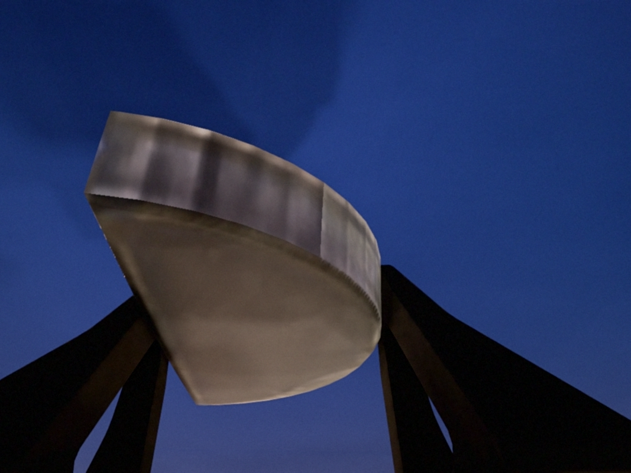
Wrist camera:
what is distance of the gray half round block at pixel column 257, row 303 to the camera
Round it. Reply in plain English.
I'd say 11 centimetres.
So how far away from us is the surface at column 448, row 368 in this picture? Round it. Reply in plain English.
Around 9 centimetres.
Estimate the true distance between the surface at column 43, row 373 and the gray half round block at pixel column 257, row 303. Round it. Reply in plain English.
Roughly 4 centimetres in a straight line.
how far away is the surface at column 83, row 430 from the camera in this shot
Round it. Reply in plain English.
It's roughly 9 centimetres from the lens.
What is the distance between the surface at column 349, row 274 and the surface at column 103, row 141, measured point to point? Round it. Reply in plain English.
About 5 centimetres, straight-line.
Which is further into the scene, the surface at column 20, row 64 or the surface at column 103, row 141? Reply in plain English.
The surface at column 20, row 64 is further away.
Which lies at a shorter distance from the camera: the surface at column 349, row 274 or the surface at column 112, row 36? Reply in plain English.
That would be the surface at column 349, row 274.
What is the depth value of the surface at column 43, row 373? Round it. Reply in plain English.
I'd say 9 centimetres.
